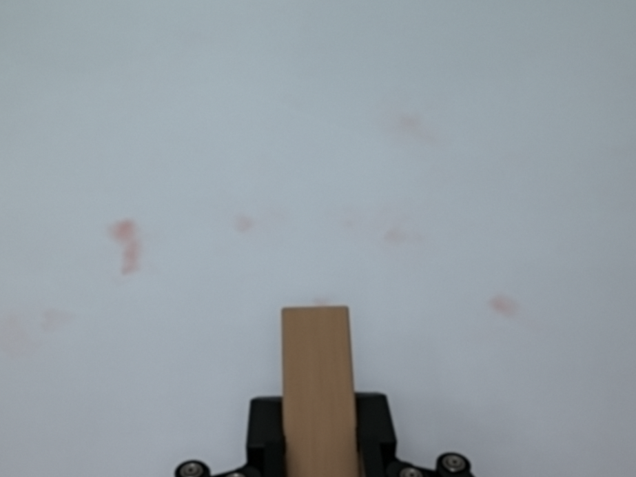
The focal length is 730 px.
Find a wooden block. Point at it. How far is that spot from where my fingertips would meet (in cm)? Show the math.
Where the fingertips would meet: pixel (317, 411), depth ~ 18.2 cm
Wooden block: pixel (309, 428), depth ~ 16.5 cm
Ahead = object depth - fingertip depth = 16.5 - 18.2 = -1.7 cm
Right of the fingertips ~ -0.2 cm
Down from the fingertips ~ 0.1 cm
Distance = sqrt(ahead**2 + right**2 + down**2) = sqrt((-1.7)**2 + (-0.2)**2 + 0.1**2) = 1.7 cm
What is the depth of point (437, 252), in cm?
24.6
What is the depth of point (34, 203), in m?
0.26
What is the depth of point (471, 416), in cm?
21.9
